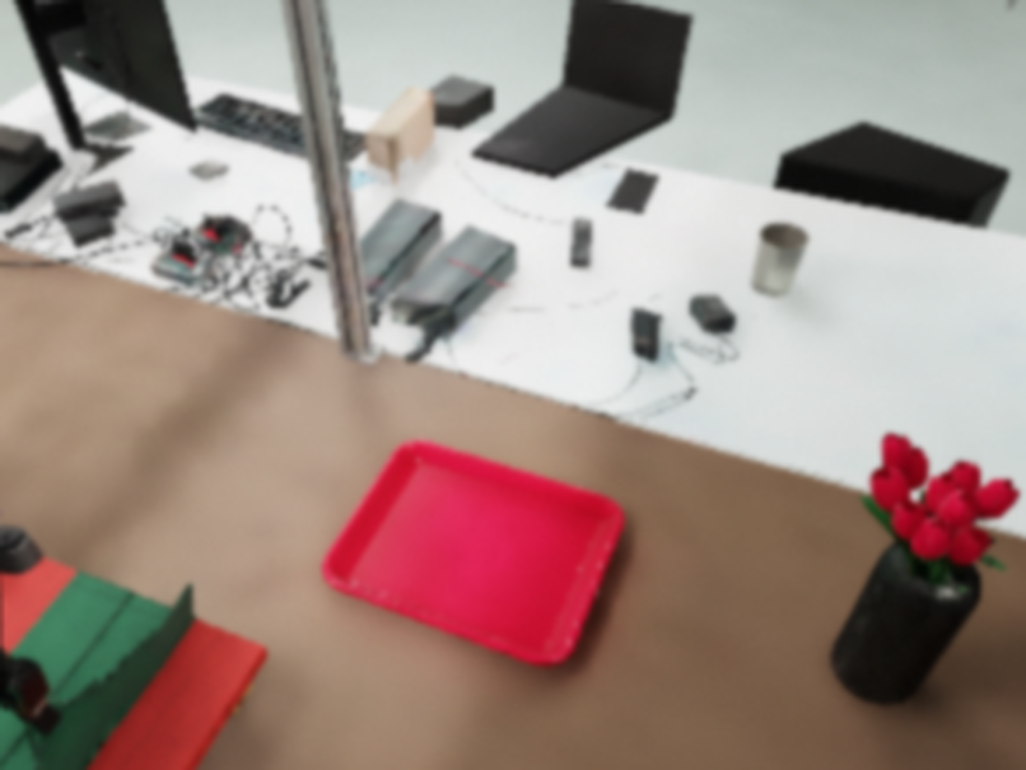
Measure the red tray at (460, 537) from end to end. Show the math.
Physical size ≈ 33.8 cm
Edge pixels: (361, 502), (598, 592)
Apparent size = √((598 − 361)² + (592 − 502)²) = 254 px
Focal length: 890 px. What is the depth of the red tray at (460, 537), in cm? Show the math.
Distance from the camera = focal length × physical size / apparent size = 890 × 33.8 / 254 = 118.4 cm
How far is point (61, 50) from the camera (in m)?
2.044
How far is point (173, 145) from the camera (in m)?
1.979
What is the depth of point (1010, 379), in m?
1.361
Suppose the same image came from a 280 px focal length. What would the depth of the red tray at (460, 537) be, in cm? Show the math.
Distance from the camera = focal length × physical size / apparent size = 280 × 33.8 / 254 = 37.3 cm
